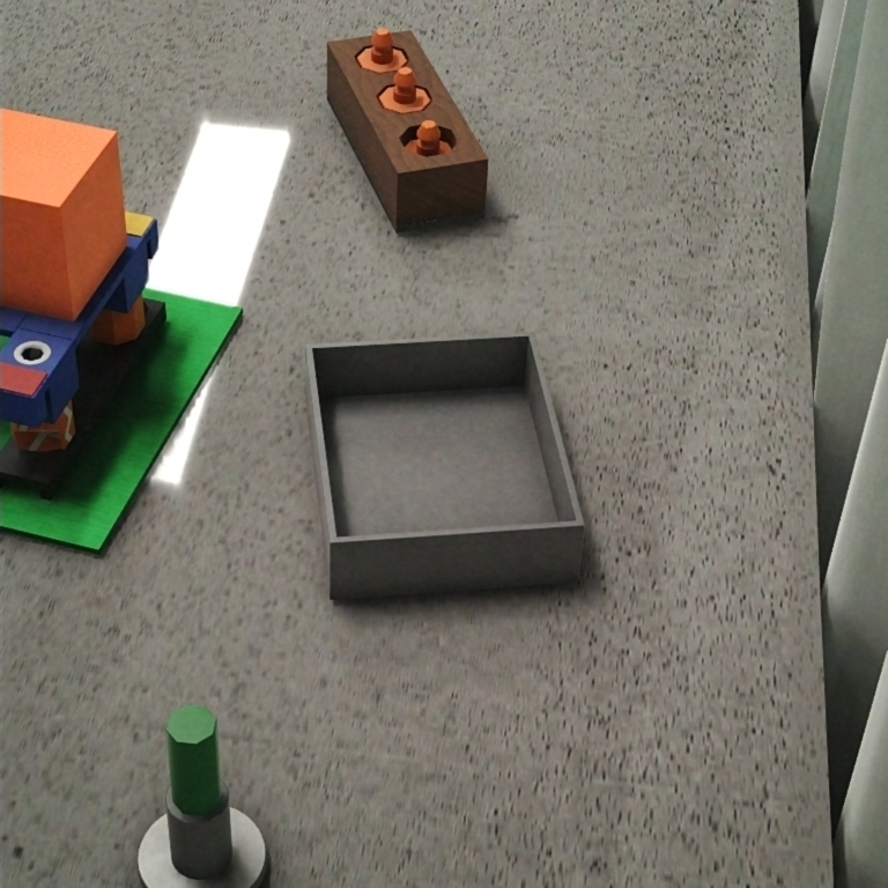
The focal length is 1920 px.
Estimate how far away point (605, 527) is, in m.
0.829
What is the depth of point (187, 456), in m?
0.852
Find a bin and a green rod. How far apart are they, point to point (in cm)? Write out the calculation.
Bin: at (406, 471), depth: about 84.4 cm
Green rod: at (192, 784), depth: about 65.0 cm
Gap in the image plane: about 12.4 cm
Depth gap = 84.4 - 65.0 = 19.4 cm
Total distance = sqrt(gap in the image plane^2 + depth gap^2) = sqrt(12.4^2 + 19.4^2) = 23.0 cm
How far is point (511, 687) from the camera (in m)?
0.762
